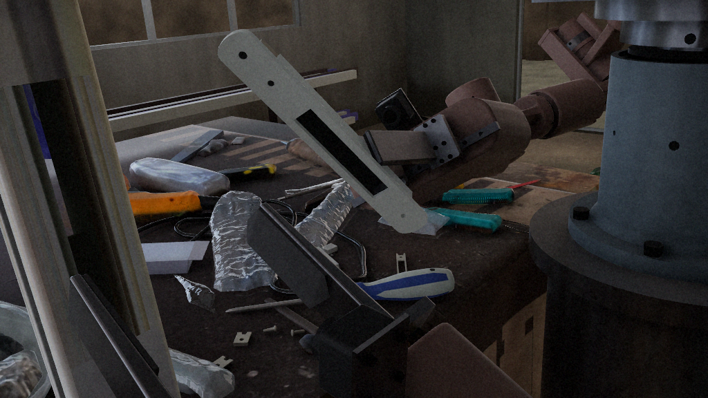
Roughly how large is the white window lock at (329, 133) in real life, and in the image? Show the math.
Real size ≈ 19.2 cm
Edge pixels: (227, 35), (424, 225)
Size in the image = √((424 - 227)² + (225 - 35)²) = 274 px
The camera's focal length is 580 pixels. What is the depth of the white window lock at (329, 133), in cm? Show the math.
Distance from the camera = focal length × real size / size in the image = 580 × 19.2 / 274 = 40.6 cm
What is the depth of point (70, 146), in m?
0.31
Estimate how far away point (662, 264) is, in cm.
31.5
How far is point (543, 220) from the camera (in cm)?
40.2
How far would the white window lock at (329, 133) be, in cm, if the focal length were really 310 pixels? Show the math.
Distance from the camera = focal length × real size / size in the image = 310 × 19.2 / 274 = 21.7 cm
